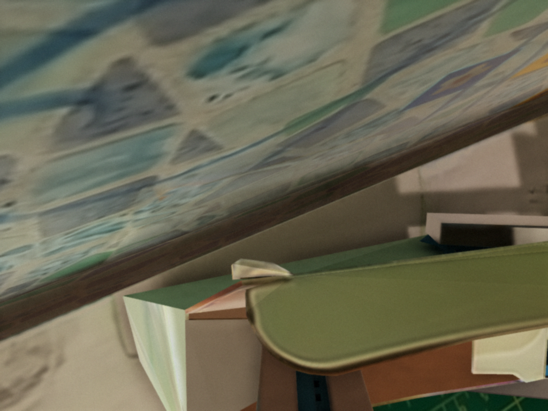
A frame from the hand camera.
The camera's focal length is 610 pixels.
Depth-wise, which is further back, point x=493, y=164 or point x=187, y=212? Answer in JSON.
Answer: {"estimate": "point x=493, y=164"}
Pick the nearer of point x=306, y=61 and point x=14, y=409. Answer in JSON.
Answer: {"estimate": "point x=306, y=61"}
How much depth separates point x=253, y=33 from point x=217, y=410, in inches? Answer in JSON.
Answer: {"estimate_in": 2.3}
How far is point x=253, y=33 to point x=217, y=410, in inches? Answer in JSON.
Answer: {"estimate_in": 3.3}
